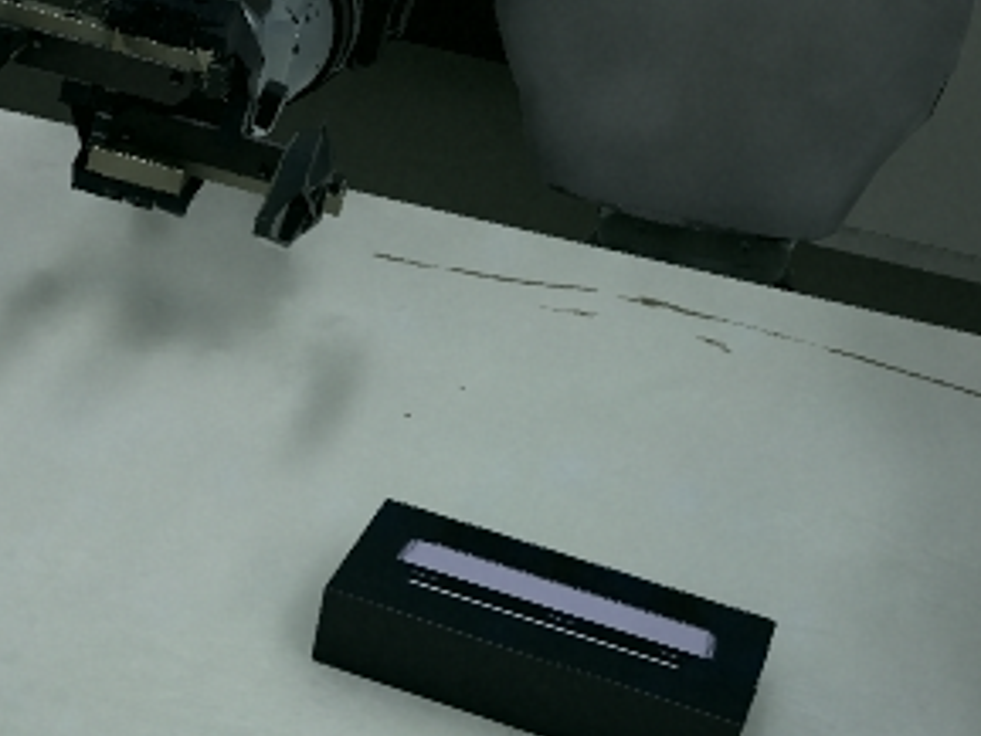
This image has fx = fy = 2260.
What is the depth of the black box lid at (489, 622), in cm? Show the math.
True size: about 11.0 cm
Edges: (336, 572), (749, 709)
Size in pixels = sqrt((749 - 336)^2 + (709 - 572)^2) = 435 px
Depth = focal length * true size / size in pixels = 2260 * 11.0 / 435 = 57.1 cm
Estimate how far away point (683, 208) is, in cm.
93.1
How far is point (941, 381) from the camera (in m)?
0.809
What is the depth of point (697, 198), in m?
0.926
